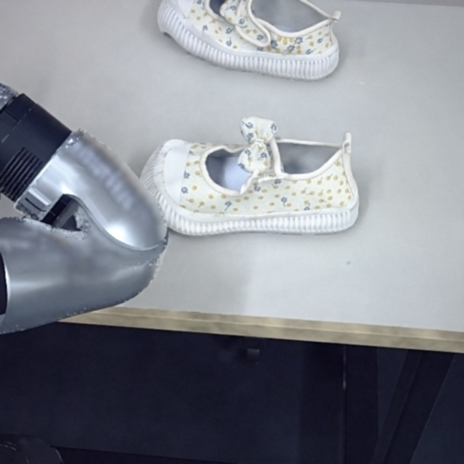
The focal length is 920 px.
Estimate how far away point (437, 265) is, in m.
0.755
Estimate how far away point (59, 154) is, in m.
0.570
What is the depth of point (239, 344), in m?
1.606
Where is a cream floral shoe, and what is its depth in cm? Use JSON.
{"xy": [286, 191], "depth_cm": 73.5}
